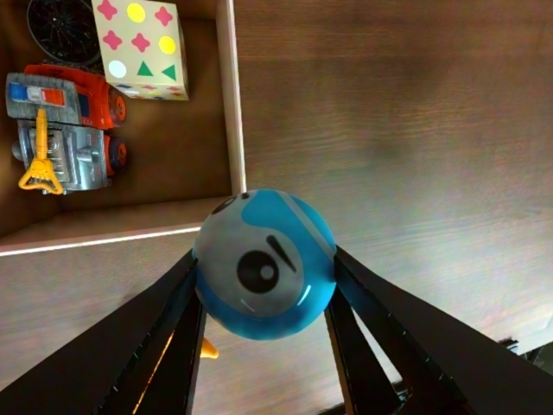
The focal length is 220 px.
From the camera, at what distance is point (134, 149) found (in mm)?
221

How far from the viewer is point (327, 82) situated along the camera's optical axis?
10.43 inches

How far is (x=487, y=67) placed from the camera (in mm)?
326

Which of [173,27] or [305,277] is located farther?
[173,27]

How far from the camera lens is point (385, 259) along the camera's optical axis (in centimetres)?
36.5

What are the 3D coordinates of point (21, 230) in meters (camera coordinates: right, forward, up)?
(-0.208, 0.168, -0.018)

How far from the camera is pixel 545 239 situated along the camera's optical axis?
1.566 ft

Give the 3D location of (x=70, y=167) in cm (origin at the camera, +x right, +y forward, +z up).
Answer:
(-15.5, 15.6, 3.1)

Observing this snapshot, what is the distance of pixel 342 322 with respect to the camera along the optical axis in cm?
8.2

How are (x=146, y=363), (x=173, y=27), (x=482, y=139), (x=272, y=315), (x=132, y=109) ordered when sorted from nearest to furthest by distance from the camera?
(x=146, y=363), (x=272, y=315), (x=173, y=27), (x=132, y=109), (x=482, y=139)

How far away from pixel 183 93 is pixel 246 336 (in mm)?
208

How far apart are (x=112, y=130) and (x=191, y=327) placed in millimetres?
225

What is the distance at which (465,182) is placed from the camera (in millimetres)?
372

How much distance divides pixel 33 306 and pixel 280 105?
0.36 m

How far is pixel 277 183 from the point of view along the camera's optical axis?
0.28 m

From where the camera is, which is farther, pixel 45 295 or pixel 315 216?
pixel 45 295

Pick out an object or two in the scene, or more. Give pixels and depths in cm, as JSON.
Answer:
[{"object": "patterned cube", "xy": [141, 69], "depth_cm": 16.2}]

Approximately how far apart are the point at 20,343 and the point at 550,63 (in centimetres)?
82.2
